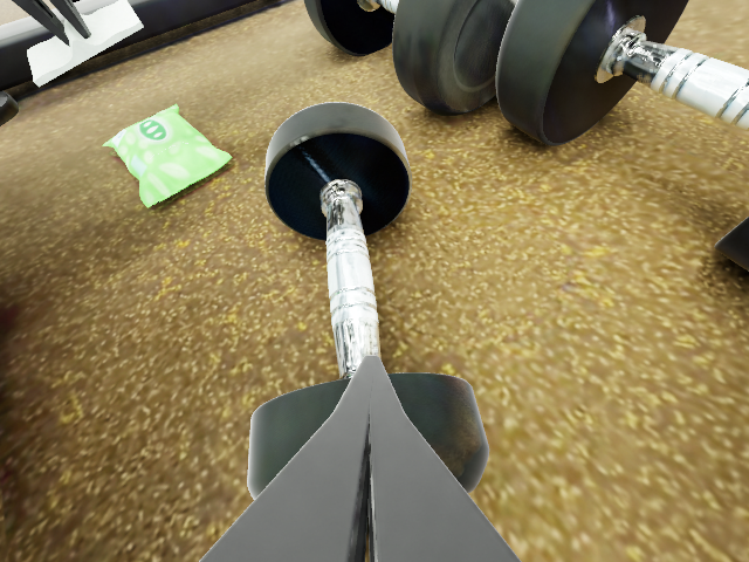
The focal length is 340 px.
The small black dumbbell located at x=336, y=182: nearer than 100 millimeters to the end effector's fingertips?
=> no
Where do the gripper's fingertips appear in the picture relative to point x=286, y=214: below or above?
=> below
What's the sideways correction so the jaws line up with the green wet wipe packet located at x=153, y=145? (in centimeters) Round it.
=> left by 23 centimeters
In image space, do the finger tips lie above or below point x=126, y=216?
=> below
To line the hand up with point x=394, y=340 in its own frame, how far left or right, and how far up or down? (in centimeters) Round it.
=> right by 1 centimeter; down by 8 centimeters
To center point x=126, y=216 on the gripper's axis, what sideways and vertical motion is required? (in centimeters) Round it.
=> left by 25 centimeters; down by 4 centimeters
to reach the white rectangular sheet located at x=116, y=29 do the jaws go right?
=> no
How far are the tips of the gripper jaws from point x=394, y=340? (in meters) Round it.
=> 0.14 meters
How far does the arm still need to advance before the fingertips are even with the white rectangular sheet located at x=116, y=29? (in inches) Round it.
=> 8 inches
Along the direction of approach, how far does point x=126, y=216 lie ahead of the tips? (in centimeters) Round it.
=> 25 centimeters
